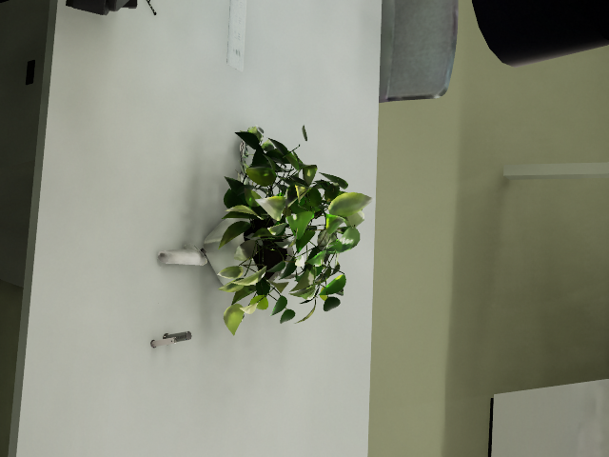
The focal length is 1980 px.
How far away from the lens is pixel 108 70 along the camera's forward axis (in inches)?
173.71

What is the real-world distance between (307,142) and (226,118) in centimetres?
32.5

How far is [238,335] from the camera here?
4.633m

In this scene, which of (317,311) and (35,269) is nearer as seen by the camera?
(35,269)

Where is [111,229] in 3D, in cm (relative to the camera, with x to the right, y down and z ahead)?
(-42.3, 0.3, 433.2)

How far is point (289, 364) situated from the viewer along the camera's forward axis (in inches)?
188.06

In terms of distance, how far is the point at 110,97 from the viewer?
440.3 cm

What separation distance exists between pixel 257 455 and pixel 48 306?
744mm

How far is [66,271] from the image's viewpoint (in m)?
4.191

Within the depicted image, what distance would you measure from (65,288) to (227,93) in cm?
79.7

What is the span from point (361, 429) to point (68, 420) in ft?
3.495

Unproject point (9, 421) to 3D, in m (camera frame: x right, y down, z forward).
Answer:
(-0.752, 0.491, 5.030)

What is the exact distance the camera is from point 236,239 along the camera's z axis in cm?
450.5

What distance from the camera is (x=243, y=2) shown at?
4.861 metres

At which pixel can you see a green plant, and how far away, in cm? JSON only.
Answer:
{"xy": [260, 252], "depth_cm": 455.0}

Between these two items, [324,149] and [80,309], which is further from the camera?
[324,149]

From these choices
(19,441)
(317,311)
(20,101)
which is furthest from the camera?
(317,311)

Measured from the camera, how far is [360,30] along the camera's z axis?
5.273 metres
